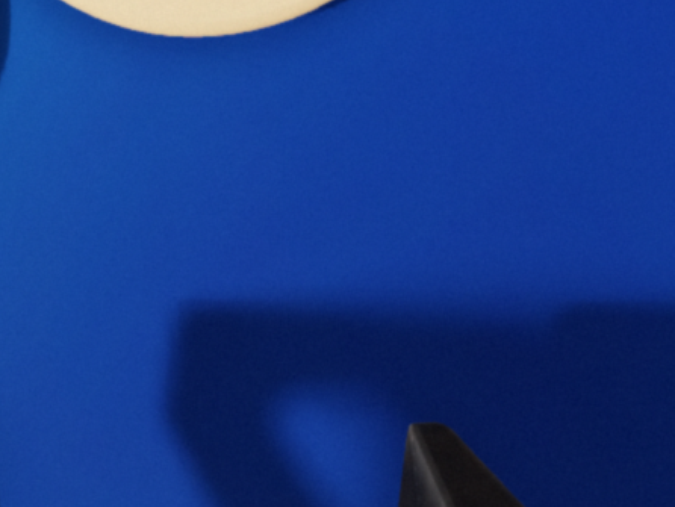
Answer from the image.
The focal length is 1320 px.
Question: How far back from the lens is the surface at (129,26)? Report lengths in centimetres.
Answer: 11.7 centimetres

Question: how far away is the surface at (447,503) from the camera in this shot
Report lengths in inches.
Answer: 3.7 inches

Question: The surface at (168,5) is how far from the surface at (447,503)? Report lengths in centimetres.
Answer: 5.0 centimetres

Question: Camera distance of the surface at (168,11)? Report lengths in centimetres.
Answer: 11.7 centimetres

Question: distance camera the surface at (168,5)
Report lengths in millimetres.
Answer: 116 millimetres

